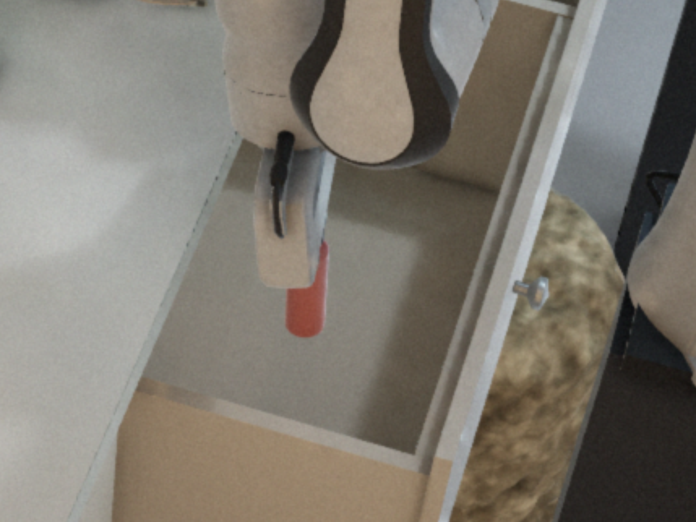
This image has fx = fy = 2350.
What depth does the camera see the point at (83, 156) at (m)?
1.65m
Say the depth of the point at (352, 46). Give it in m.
1.36m
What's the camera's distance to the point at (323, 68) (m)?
1.38m
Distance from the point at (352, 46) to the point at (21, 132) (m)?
0.38m
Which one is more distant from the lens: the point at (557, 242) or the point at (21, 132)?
The point at (557, 242)
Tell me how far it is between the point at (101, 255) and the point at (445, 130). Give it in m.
0.31m
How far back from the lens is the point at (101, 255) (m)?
1.59m
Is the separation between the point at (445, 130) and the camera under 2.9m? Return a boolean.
True
